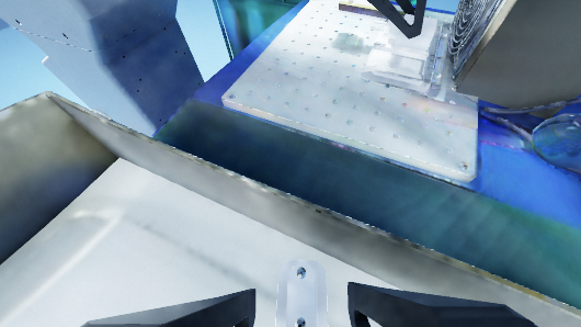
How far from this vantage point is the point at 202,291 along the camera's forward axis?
159 mm

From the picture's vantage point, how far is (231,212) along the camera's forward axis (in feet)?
0.629

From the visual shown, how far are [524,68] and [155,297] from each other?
1.264 ft

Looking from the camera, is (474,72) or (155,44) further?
(155,44)

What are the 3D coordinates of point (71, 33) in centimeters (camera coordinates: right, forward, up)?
(-30.5, 34.4, 18.2)

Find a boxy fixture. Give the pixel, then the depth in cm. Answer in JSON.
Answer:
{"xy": [403, 59], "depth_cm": 28.3}

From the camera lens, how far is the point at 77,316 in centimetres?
15.4

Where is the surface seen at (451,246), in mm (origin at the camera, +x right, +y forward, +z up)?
(132, 167, -68)

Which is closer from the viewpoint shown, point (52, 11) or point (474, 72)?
point (474, 72)

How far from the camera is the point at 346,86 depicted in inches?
10.66

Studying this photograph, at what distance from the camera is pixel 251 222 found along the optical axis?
0.185 meters

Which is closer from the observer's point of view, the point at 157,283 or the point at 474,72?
the point at 157,283

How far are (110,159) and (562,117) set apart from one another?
1.456 ft

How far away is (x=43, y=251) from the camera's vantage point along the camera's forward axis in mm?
183

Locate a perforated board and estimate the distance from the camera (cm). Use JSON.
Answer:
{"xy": [333, 35], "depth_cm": 33.7}

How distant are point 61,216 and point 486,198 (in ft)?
1.223

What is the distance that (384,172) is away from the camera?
0.209m

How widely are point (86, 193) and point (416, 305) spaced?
26.9cm

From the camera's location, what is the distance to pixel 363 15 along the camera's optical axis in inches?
14.49
